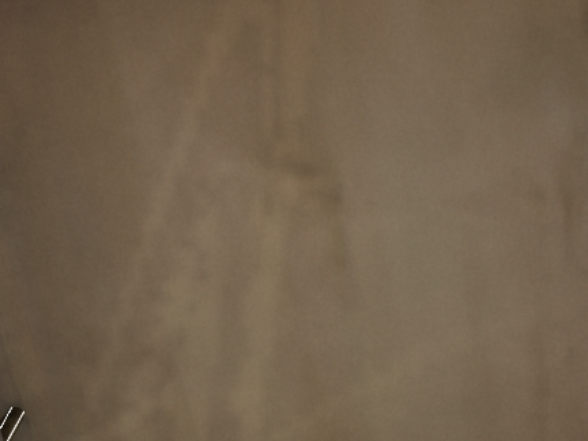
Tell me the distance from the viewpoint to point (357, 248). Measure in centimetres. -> 59.0 cm.
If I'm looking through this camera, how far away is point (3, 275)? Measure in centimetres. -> 64.1 cm.
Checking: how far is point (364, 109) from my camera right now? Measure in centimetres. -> 54.9 cm.
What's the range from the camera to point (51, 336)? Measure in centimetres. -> 65.8 cm.
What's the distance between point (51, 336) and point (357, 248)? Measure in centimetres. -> 17.5 cm.
